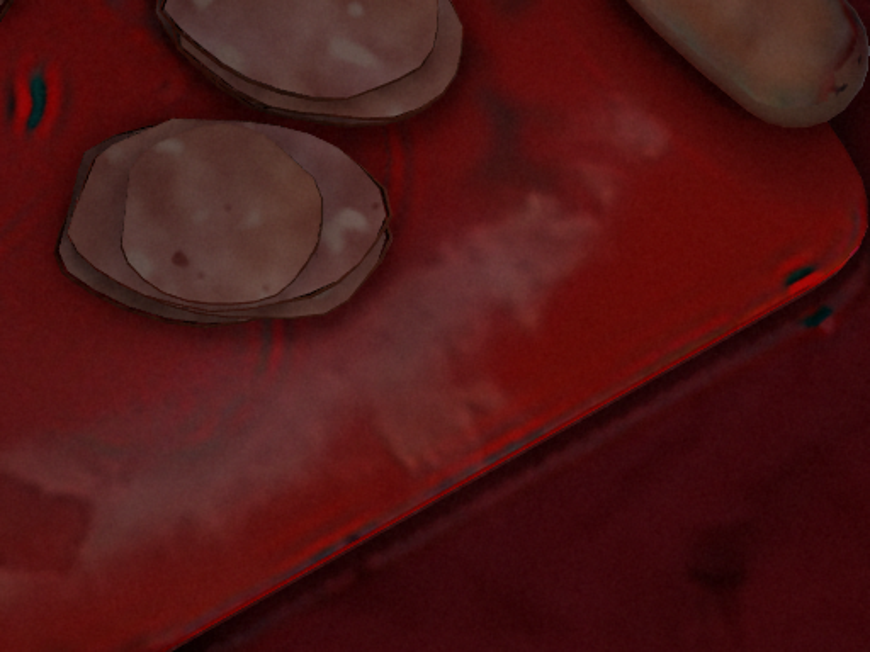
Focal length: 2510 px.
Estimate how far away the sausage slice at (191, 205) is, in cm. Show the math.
Actual size ≈ 6.1 cm
Opposite edges: (84, 179), (371, 251)
Size in pixels = √((371 − 84)² + (251 − 179)²) = 296 px
Distance = focal length × actual size / size in pixels = 2510 × 6.1 / 296 = 51.7 cm
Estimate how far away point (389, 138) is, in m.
0.535
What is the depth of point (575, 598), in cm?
52.3
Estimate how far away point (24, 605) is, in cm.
50.5
